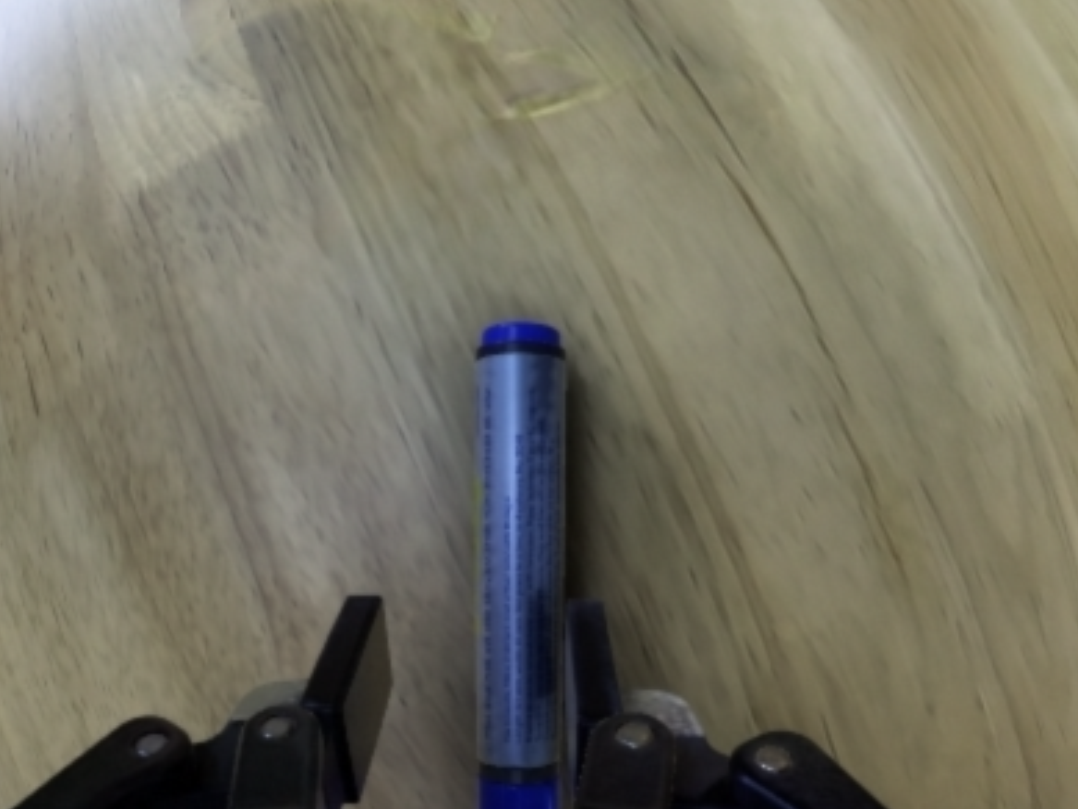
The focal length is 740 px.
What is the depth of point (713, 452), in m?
0.160
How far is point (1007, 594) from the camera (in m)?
0.158
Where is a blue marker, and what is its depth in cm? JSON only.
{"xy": [505, 588], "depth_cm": 14.2}
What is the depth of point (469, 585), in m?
0.161
